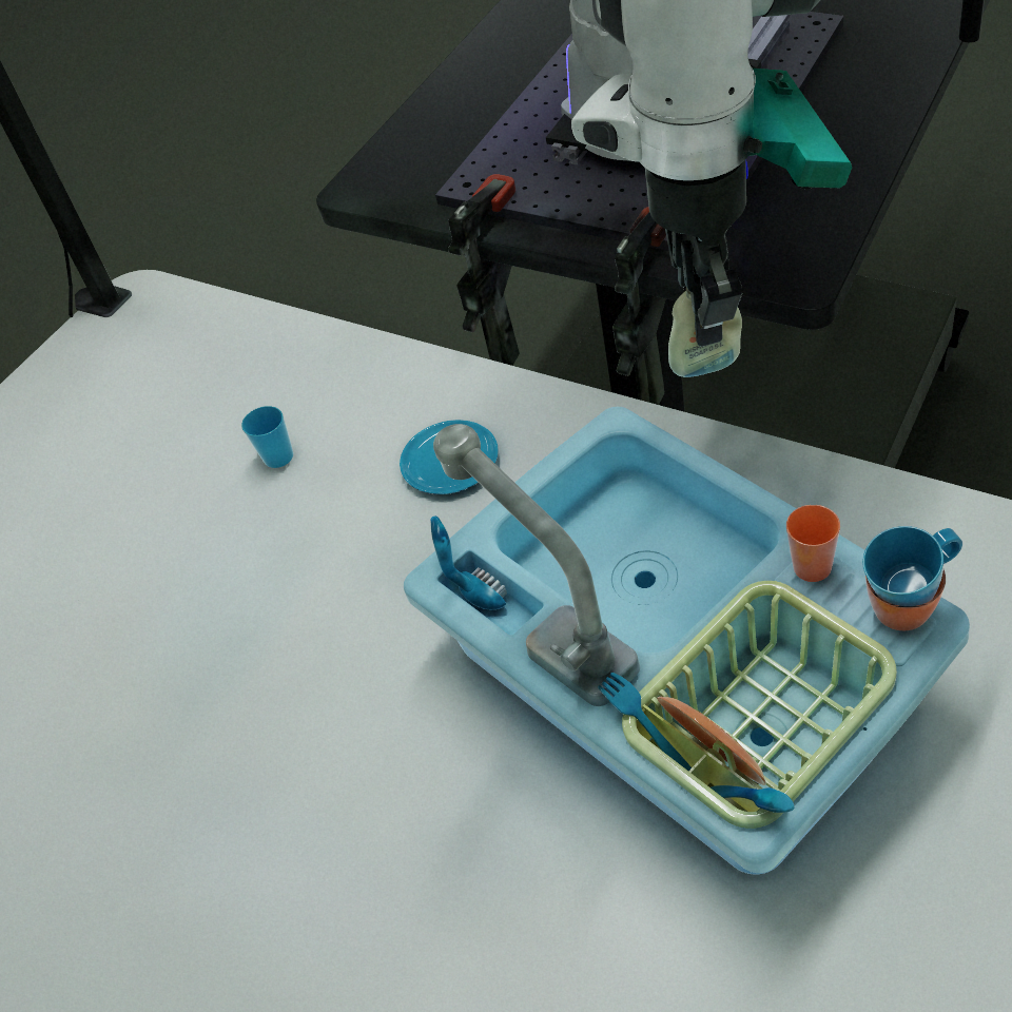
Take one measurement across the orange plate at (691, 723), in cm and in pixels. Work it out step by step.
Physical size ≈ 9.0 cm
Edge pixels: (660, 696), (763, 774)
Apparent size = √((763 − 660)² + (774 − 696)²) = 129 px
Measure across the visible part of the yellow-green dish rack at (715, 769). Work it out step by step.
Physical size ≈ 14.2 cm
Edge pixels: (692, 639), (829, 760)
Apparent size = √((829 − 692)² + (760 − 639)²) = 183 px
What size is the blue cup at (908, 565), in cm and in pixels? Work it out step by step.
Physical size ≈ 5.8 cm
Edge pixels: (862, 563), (943, 568)
Apparent size = √((943 − 862)² + (568 − 563)²) = 81 px
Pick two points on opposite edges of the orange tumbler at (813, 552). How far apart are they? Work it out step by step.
Physical size ≈ 6.2 cm
Edge pixels: (813, 505), (813, 581)
Apparent size = 581 − 505 = 76 px
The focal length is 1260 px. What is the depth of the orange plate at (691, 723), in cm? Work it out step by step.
Distance = focal length × physical size ÷ apparent size = 1260 × 9.0 ÷ 129 = 87.9 cm
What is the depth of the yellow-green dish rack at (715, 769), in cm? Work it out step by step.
Distance = focal length × physical size ÷ apparent size = 1260 × 14.2 ÷ 183 = 97.8 cm
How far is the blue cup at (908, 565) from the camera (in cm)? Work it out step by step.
Distance = focal length × physical size ÷ apparent size = 1260 × 5.8 ÷ 81 = 90.2 cm
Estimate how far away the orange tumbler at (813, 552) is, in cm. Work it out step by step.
Distance = focal length × physical size ÷ apparent size = 1260 × 6.2 ÷ 76 = 102.8 cm
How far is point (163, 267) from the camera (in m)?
2.59
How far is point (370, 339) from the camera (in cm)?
138.9
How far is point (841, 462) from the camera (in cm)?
121.1
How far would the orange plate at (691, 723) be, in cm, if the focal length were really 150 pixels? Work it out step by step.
Distance = focal length × physical size ÷ apparent size = 150 × 9.0 ÷ 129 = 10.5 cm
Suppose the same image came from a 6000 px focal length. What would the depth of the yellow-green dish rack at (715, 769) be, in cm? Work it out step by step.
Distance = focal length × physical size ÷ apparent size = 6000 × 14.2 ÷ 183 = 465.6 cm
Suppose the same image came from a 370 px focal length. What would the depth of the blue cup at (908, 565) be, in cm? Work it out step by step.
Distance = focal length × physical size ÷ apparent size = 370 × 5.8 ÷ 81 = 26.5 cm
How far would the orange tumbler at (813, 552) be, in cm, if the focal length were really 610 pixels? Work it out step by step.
Distance = focal length × physical size ÷ apparent size = 610 × 6.2 ÷ 76 = 49.8 cm
